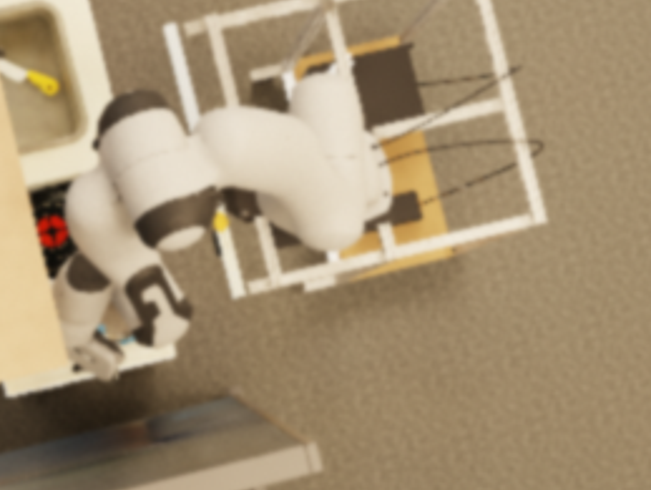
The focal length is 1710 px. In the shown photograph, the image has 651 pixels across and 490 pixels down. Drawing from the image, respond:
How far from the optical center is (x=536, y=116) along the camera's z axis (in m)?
3.598

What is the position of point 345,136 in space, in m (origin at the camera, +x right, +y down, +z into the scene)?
(0.028, -0.152, 2.418)

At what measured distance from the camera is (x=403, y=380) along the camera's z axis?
11.513 ft

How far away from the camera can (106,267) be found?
2.352 metres

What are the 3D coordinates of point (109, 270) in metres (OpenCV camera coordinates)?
(-0.300, 0.035, 2.357)

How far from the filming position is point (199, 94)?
350.3 cm

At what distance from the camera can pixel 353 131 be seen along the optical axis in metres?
2.427

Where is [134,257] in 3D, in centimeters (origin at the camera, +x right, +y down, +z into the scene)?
(-26.4, 1.7, 234.9)

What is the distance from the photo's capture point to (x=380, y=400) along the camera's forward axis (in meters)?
3.499

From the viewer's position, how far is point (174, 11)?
138.24 inches

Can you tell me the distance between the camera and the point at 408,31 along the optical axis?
3416mm

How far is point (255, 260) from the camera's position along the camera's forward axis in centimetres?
348.9
